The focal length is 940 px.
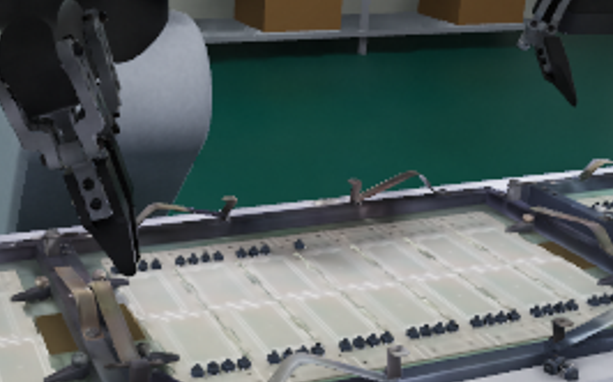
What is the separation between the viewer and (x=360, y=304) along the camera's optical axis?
583 mm

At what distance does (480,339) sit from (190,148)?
37.6cm

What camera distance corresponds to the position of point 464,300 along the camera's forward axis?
59.8 centimetres

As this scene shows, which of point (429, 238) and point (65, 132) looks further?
point (429, 238)

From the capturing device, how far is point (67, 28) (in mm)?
398

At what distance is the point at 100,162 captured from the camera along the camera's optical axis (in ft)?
1.350

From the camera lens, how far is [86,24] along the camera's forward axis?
16.89 inches

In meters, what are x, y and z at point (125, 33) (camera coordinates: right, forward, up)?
(-0.151, 0.778, 0.132)

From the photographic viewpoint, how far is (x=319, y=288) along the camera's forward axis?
23.66 inches

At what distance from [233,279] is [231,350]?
0.307ft

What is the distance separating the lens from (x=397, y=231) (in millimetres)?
703

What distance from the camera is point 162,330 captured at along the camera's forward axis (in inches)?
21.09

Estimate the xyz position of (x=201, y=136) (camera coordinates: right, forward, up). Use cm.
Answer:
(-9.4, 83.3, 4.8)

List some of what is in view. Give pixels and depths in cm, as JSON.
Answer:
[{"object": "pale rectangular panel", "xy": [17, 355], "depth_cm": 49.9}]

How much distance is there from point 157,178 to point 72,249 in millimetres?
271

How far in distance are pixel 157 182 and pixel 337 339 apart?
394 mm
